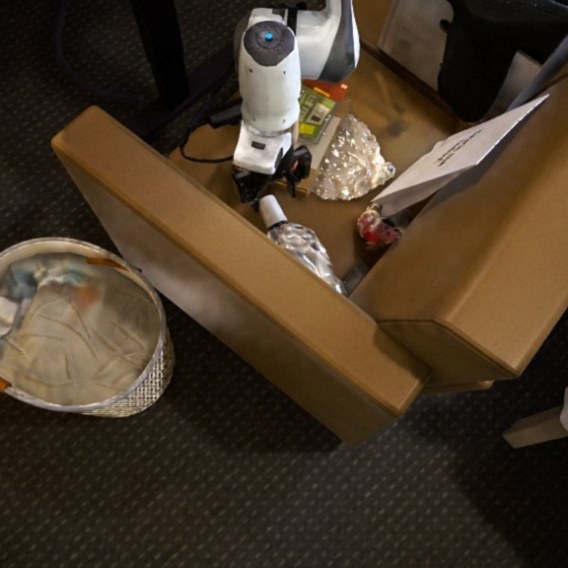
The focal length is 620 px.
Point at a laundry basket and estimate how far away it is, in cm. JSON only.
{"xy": [28, 347], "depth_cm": 125.3}
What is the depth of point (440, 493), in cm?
150.3
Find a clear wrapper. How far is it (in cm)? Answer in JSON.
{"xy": [360, 157], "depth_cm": 124.8}
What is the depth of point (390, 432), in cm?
154.2
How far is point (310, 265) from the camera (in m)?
1.127
